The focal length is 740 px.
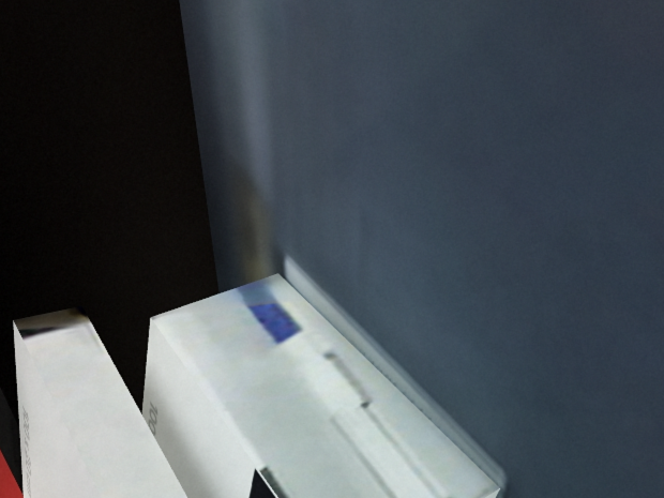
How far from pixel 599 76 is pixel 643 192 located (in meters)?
0.037

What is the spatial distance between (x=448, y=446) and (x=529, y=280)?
0.415 ft

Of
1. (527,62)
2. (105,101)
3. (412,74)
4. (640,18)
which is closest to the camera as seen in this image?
(640,18)

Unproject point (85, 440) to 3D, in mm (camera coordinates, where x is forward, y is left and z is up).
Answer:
(385, 129, -100)

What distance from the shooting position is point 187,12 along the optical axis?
464 millimetres

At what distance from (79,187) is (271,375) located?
0.206 metres

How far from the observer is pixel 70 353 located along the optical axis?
430 millimetres

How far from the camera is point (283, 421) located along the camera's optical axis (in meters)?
0.386

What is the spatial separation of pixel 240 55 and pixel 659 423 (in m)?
0.290

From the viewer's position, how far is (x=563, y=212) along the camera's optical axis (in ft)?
0.831

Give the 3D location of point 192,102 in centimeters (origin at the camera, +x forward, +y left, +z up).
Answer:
(52.7, 9.9, 10.4)

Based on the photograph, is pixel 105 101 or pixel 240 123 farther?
pixel 105 101

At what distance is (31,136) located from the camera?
0.473 m

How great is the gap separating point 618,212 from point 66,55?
1.166ft

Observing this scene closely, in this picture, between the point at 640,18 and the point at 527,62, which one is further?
the point at 527,62

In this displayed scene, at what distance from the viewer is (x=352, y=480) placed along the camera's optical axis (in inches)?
14.12

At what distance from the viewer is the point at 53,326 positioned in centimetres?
44.4

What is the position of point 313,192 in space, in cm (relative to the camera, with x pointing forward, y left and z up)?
(40.8, 1.0, 3.1)

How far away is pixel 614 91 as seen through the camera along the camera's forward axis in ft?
0.717

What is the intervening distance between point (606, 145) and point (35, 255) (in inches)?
16.30

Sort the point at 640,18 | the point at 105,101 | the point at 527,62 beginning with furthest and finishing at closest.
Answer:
the point at 105,101 > the point at 527,62 > the point at 640,18

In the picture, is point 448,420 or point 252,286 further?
point 252,286

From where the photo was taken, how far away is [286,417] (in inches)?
15.30
